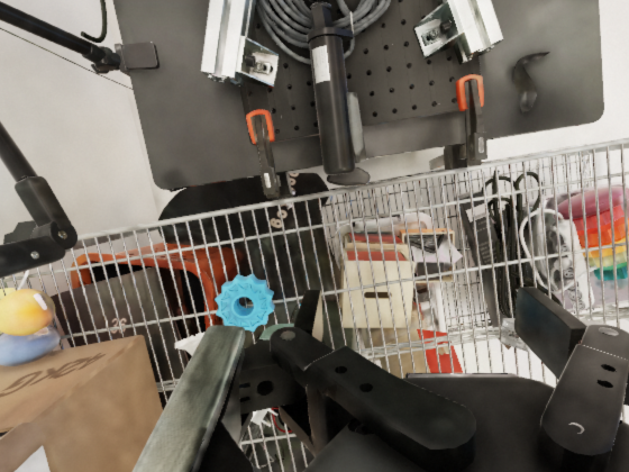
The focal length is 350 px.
the dark curved strip at (525, 82) observed depth	43.5 cm
closer: point (388, 447) or point (243, 292)	point (388, 447)
distant one of point (94, 102), point (235, 61)	point (94, 102)
range to point (572, 97)	43.9 cm
sensor-to-point (397, 134) distance	46.1 cm
